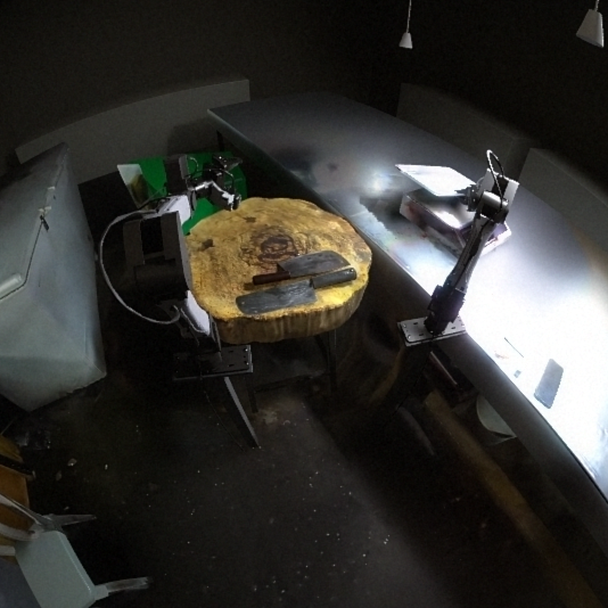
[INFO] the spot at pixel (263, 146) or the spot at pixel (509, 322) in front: the spot at pixel (509, 322)
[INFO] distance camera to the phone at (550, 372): 737 millimetres
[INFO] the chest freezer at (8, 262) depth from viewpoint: 919 millimetres
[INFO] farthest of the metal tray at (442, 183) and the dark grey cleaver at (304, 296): the metal tray
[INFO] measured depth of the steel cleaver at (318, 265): 1005 millimetres
